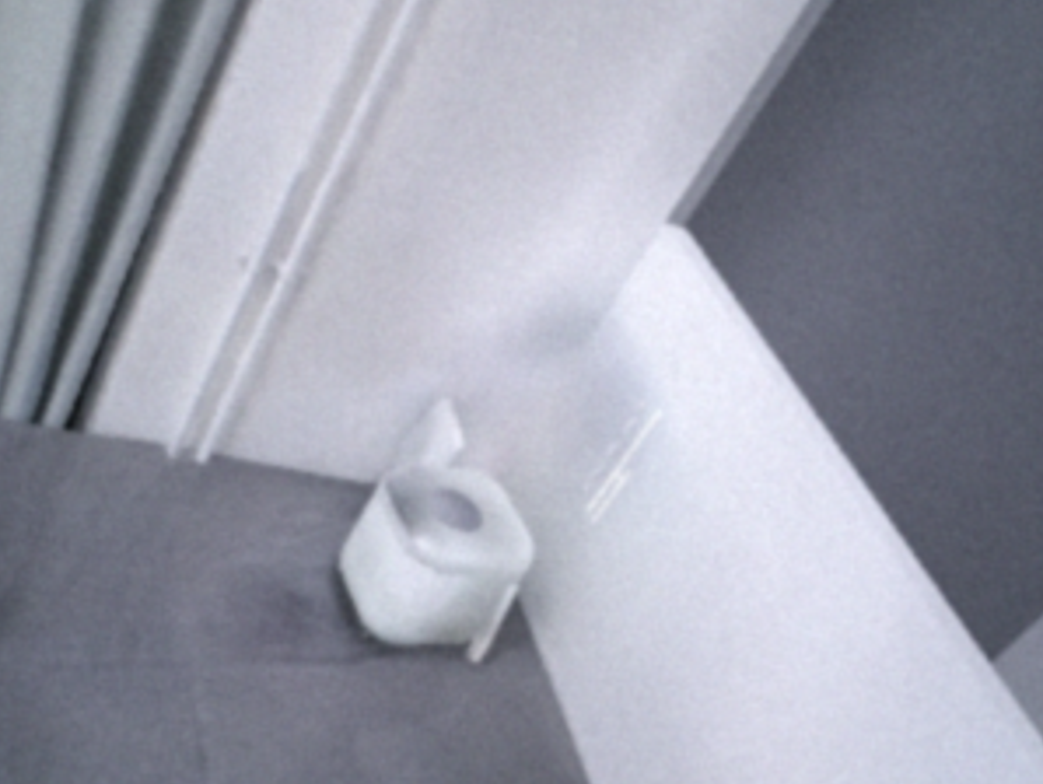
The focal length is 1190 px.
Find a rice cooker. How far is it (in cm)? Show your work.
Position in the image: (428, 544)
Edge pixels: (371, 499), (521, 574)
Apparent size = √((521 - 371)² + (574 - 499)²) = 168 px
True size ≈ 23.2 cm
Distance = focal length × true size / apparent size = 1190 × 23.2 / 168 = 164.3 cm
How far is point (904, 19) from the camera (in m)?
1.91
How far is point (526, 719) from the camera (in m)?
1.71
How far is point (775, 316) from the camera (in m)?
2.27
